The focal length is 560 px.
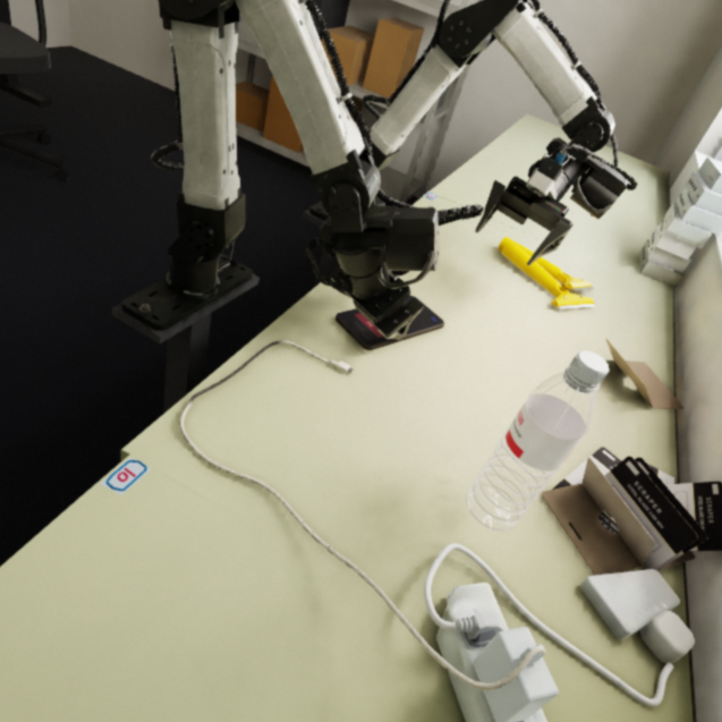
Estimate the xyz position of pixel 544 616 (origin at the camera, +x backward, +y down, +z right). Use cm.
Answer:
(-55.9, 25.4, 18.3)

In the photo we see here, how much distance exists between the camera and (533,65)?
856 mm

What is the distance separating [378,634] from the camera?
50.2cm

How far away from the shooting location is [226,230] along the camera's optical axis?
2.265 feet

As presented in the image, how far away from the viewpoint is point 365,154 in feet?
2.124

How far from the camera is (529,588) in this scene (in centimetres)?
57.9

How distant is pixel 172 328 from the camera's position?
2.378 feet

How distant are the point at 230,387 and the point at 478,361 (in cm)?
38.6

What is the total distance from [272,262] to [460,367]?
163.4 cm

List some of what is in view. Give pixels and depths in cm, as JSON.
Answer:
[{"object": "charging cable", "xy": [535, 650], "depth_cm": 39.5}, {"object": "open packaging card", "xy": [629, 551], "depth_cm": 64.5}, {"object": "clear water bottle", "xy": [517, 484], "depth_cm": 57.2}, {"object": "white power adapter", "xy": [619, 599], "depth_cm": 57.6}]

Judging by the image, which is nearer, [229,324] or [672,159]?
[229,324]

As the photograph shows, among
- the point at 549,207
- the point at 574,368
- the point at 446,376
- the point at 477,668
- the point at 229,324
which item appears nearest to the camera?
the point at 477,668

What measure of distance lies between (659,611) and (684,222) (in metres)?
0.921

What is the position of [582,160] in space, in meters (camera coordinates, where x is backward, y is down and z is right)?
(-0.879, -0.314, 0.346)

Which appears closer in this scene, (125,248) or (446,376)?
(446,376)

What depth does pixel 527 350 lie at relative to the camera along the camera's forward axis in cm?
92.3

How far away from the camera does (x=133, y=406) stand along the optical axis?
5.162 ft

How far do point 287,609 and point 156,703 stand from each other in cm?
12.3
